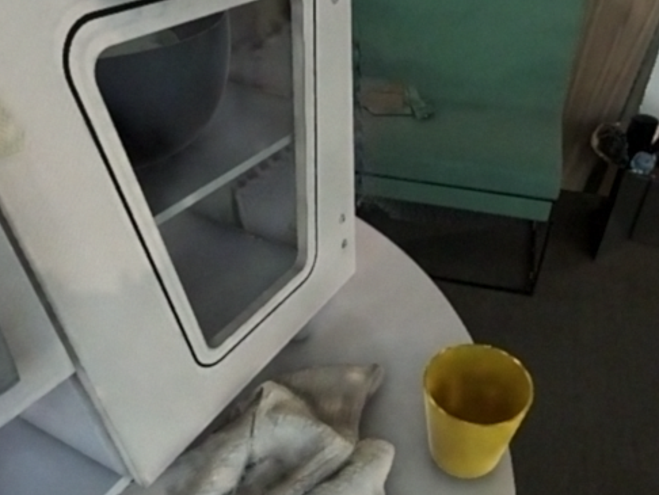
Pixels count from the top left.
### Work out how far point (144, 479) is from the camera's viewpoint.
33.2 centimeters

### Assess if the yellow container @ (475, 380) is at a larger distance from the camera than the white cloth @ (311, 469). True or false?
True

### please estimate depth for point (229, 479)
34.5 centimeters

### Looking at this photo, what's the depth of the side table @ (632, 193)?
177.9 centimeters

